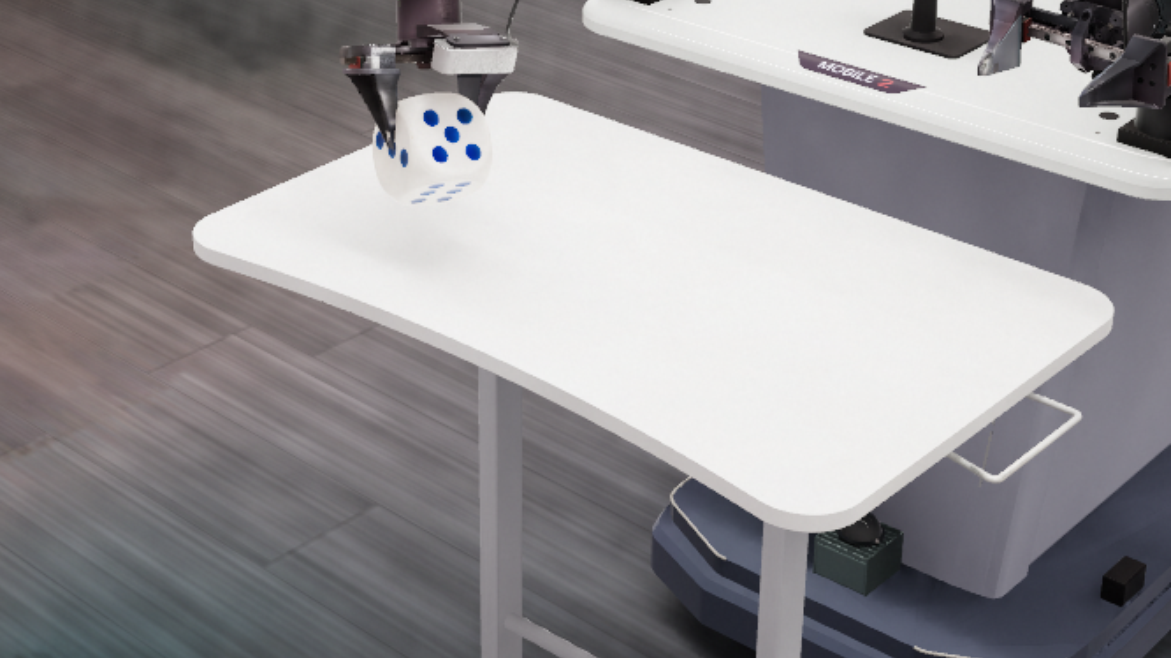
### Tell me how wide the white die at (438, 139) is.
A) 0.1 meters
B) 0.2 meters
A

### Please report the distance between the lens and the white die at (438, 139).
A) 1.9 meters
B) 3.7 meters
C) 7.1 meters
D) 1.0 meters
A

